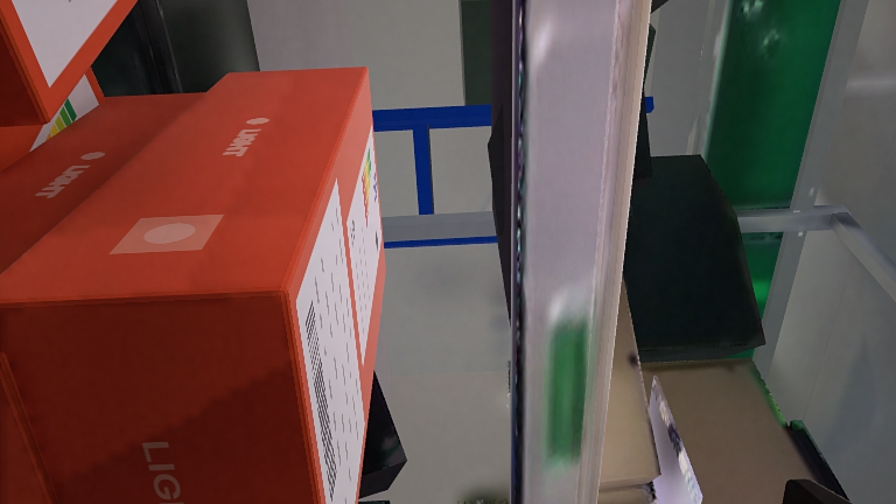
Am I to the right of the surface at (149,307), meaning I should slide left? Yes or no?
yes
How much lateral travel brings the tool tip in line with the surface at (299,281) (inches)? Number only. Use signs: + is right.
-1.2
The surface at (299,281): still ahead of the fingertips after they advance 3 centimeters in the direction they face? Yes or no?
yes
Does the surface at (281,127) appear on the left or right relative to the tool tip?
left
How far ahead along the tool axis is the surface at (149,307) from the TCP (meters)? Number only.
0.033
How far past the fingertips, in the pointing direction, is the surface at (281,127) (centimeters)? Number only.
13.5
